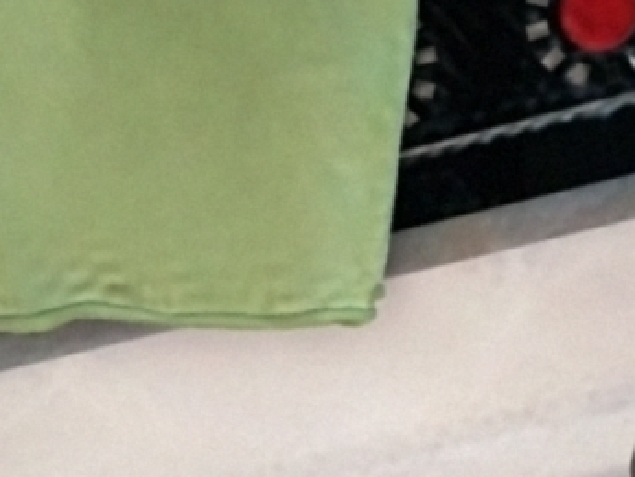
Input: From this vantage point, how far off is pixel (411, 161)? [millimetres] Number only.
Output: 190
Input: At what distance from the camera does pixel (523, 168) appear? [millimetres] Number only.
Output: 190
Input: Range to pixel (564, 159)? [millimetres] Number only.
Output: 190
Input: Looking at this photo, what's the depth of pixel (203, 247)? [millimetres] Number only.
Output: 181
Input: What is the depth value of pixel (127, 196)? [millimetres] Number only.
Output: 180
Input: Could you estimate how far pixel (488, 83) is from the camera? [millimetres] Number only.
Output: 188
